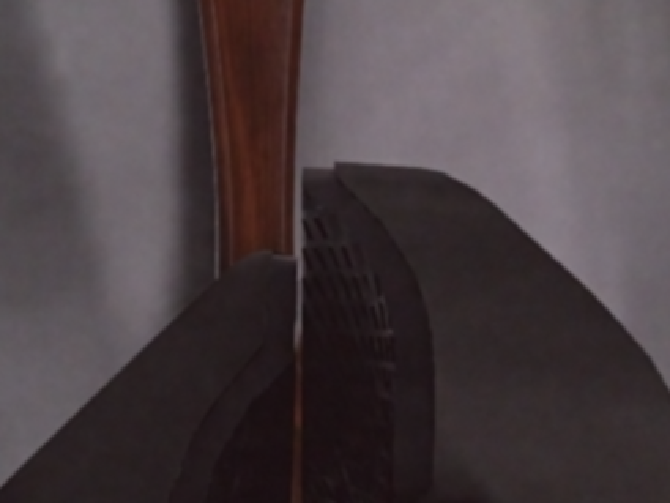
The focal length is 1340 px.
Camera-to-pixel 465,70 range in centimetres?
Around 18 centimetres

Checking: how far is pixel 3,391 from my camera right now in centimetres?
Around 19 centimetres

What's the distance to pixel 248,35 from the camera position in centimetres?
Around 16 centimetres

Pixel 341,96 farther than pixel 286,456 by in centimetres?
Around 6 centimetres

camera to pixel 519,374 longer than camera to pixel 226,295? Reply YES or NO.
NO

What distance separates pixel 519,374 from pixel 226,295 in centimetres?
Around 4 centimetres

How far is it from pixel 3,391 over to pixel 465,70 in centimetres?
Around 8 centimetres

